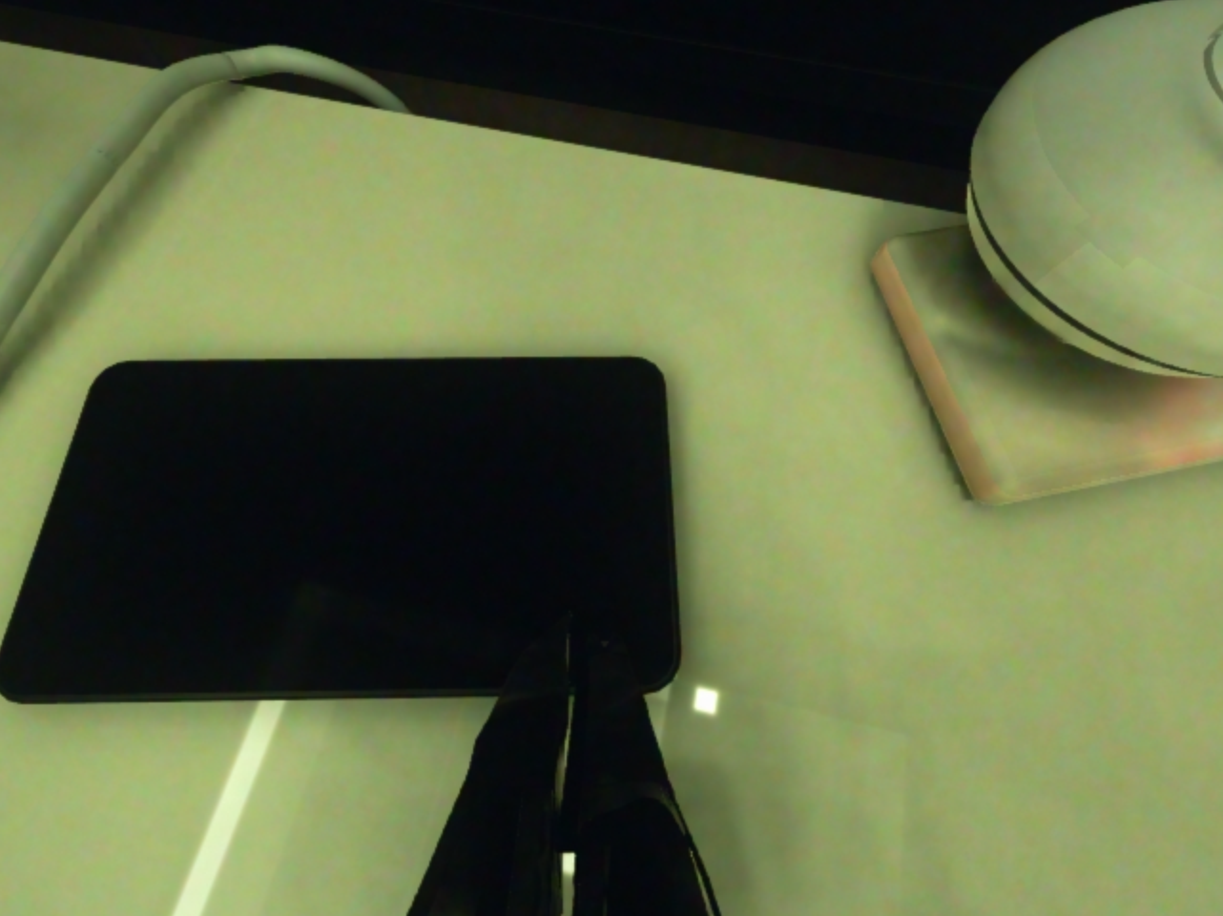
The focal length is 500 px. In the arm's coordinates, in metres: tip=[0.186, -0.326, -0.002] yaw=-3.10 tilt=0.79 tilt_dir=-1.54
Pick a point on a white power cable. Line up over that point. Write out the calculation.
White power cable: pixel (27, 254)
Where the gripper would land: (584, 644)
Gap right in the picture ~ -0.156 m
Gap up in the picture ~ 0.103 m
Picture right, in the arm's axes = (cos(yaw), sin(yaw)) = (cos(-3.10), sin(-3.10)) = (-0.999, -0.042)
Picture up, in the arm's axes = (-sin(yaw), cos(yaw)) = (0.042, -0.999)
Move = gap right * picture right + gap up * picture up = -0.156 * (-0.999, -0.042) + 0.103 * (0.042, -0.999) = (0.160, -0.096) m
Target = tip + move = (0.186, -0.326) + (0.160, -0.096) = (0.346, -0.422) m
Length of the move = sqrt(0.160**2 + (-0.096)**2) = 0.187 m
Lined up already (within 0.02 m)? 0.187 >= 0.02, so no
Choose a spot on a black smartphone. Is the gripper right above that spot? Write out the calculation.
Black smartphone: pixel (437, 468)
Where the gripper would land: (584, 644)
Gap right in the picture ~ -0.038 m
Gap up in the picture ~ 0.042 m
Picture right, in the arm's axes = (cos(yaw), sin(yaw)) = (cos(-3.10), sin(-3.10)) = (-0.999, -0.042)
Picture up, in the arm's axes = (-sin(yaw), cos(yaw)) = (0.042, -0.999)
Move = gap right * picture right + gap up * picture up = -0.038 * (-0.999, -0.042) + 0.042 * (0.042, -0.999) = (0.040, -0.040) m
Target = tip + move = (0.186, -0.326) + (0.040, -0.040) = (0.226, -0.366) m
Length of the move = sqrt(0.040**2 + (-0.040)**2) = 0.057 m
Lined up (within 0.02 m)? 0.057 >= 0.02, so no
